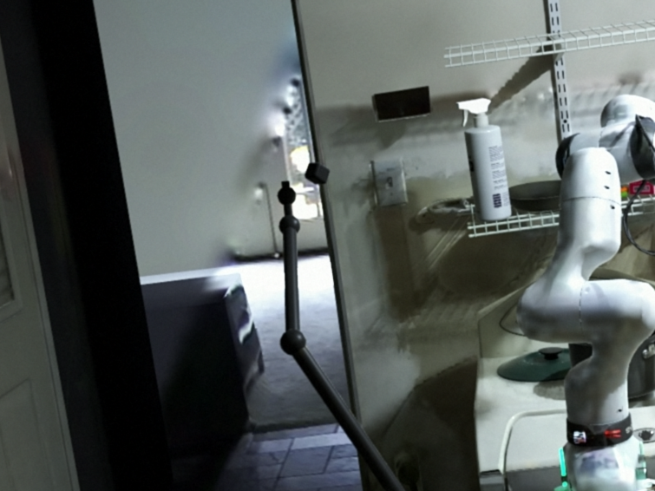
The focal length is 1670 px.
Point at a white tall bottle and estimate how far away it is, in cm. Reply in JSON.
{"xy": [483, 155], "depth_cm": 371.3}
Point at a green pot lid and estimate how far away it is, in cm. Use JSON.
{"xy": [529, 368], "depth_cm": 359.7}
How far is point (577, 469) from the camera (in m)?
2.934
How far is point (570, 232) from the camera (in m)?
2.952
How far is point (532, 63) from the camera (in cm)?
398.2
